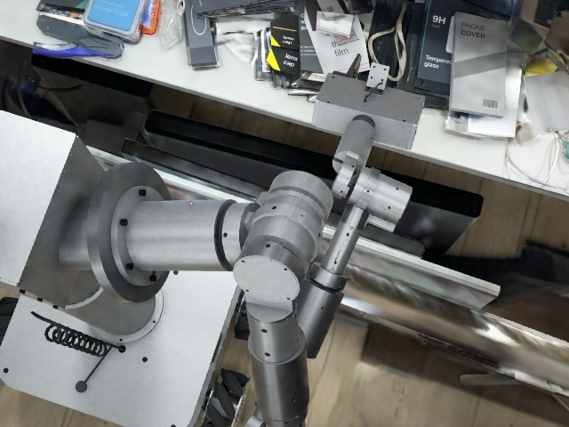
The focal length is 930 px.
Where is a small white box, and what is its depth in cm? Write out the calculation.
Position in the image: (340, 29)
Endpoints: (316, 20), (352, 27)
Span in the image = √((352 − 316)² + (27 − 20)²) = 37 px
Physical span ≈ 6.9 cm
Depth = focal length × physical span ÷ span in the image = 930 × 6.9 ÷ 37 = 173.4 cm
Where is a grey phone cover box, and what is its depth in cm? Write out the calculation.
Position in the image: (474, 71)
Endpoints: (476, 114), (481, 17)
Span in the image = √((481 − 476)² + (114 − 17)²) = 97 px
Physical span ≈ 18.8 cm
Depth = focal length × physical span ÷ span in the image = 930 × 18.8 ÷ 97 = 180.2 cm
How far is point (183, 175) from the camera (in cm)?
214.8
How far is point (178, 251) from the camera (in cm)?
103.4
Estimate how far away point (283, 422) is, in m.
1.126
